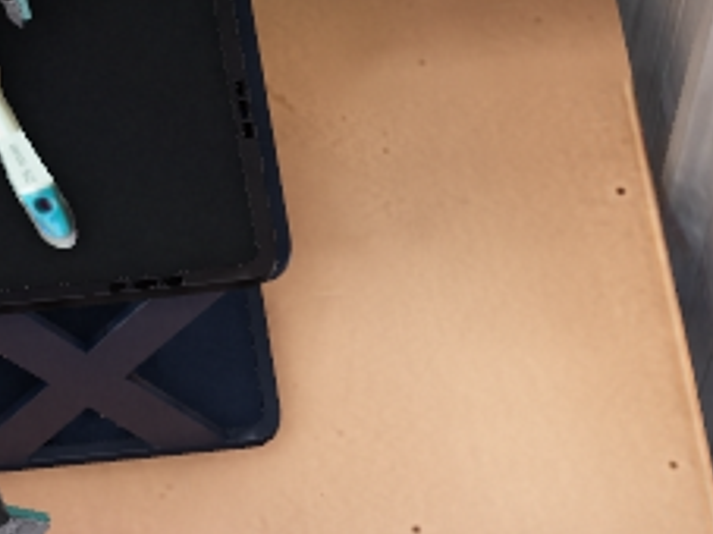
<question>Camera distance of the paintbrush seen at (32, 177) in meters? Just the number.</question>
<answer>1.52</answer>
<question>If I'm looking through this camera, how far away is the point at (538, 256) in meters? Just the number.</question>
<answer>1.73</answer>
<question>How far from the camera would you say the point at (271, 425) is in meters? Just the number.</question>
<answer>1.65</answer>
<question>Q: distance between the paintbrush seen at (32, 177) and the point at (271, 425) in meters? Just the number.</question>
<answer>0.22</answer>
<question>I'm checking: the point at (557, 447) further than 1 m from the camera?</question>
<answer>yes</answer>
